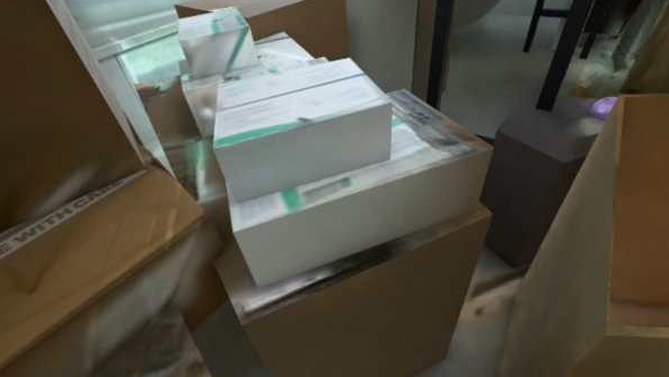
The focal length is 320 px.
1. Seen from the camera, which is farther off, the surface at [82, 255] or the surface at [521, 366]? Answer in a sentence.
My answer is the surface at [521, 366].
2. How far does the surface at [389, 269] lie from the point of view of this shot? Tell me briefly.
Roughly 265 millimeters.
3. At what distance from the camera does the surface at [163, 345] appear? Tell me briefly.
Maybe 243 millimeters.
